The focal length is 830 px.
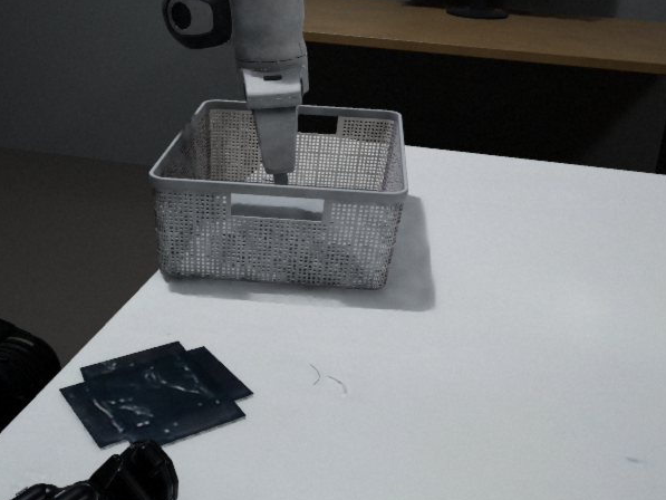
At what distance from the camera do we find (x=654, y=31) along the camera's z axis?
255.0 centimetres

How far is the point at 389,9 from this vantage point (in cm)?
269.3

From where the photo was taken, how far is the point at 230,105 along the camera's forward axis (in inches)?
50.32

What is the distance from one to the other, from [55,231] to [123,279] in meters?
0.440

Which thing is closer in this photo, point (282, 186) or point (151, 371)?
point (151, 371)

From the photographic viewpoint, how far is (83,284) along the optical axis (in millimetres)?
2418

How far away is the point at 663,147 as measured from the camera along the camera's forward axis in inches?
99.48

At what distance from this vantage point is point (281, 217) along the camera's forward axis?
3.923 feet

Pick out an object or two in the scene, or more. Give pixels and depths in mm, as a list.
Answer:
- grey rectangular container [336, 223]: 966 mm
- dark flat sheet [156, 403]: 774 mm

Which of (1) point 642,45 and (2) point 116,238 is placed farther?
(2) point 116,238

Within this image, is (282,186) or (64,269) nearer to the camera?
(282,186)

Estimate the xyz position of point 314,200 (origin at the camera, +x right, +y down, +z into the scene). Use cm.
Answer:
(-2.9, -7.5, 126.3)

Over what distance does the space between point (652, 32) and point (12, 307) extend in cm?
203.2

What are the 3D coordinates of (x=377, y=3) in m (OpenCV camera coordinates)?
(0.150, -0.827, 2.794)

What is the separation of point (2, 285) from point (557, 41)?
170.8 centimetres

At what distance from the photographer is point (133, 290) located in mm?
2397

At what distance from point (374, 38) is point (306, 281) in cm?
136.5

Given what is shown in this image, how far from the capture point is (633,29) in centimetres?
256.9
